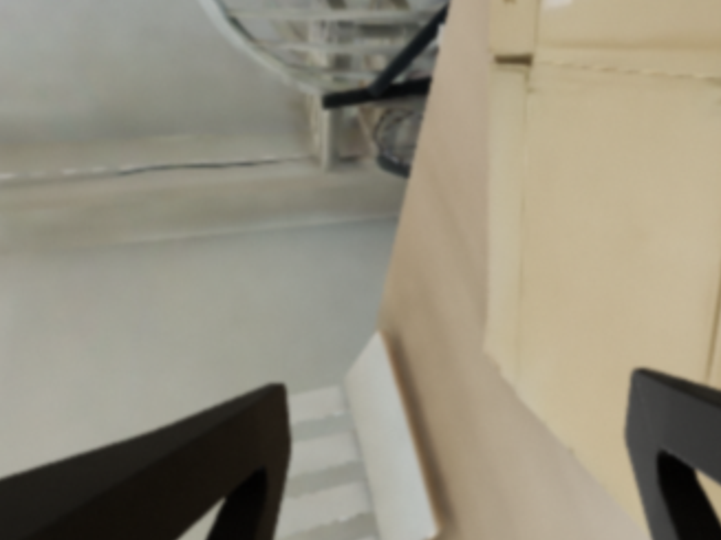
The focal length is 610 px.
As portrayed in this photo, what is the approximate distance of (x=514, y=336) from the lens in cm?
36.1

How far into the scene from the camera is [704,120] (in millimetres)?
192

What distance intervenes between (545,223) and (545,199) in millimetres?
13

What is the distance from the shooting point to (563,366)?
309 mm

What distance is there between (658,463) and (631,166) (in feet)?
0.579

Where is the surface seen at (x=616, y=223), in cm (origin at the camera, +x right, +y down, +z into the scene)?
(11.2, -2.0, 25.0)

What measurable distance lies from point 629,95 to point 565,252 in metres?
0.088

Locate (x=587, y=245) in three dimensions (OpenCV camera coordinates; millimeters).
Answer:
(108, -12, 273)

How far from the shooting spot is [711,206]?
0.195m

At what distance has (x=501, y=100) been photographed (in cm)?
33.7

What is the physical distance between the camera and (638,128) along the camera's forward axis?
0.227 metres

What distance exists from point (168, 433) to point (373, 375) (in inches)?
25.54

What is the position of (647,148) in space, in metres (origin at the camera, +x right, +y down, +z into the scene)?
(0.113, -0.048, 0.223)

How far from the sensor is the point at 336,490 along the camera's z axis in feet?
2.395

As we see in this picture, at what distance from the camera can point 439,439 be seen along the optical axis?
1.948 ft

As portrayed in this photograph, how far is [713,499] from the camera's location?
0.705 feet

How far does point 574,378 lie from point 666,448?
9.01 inches
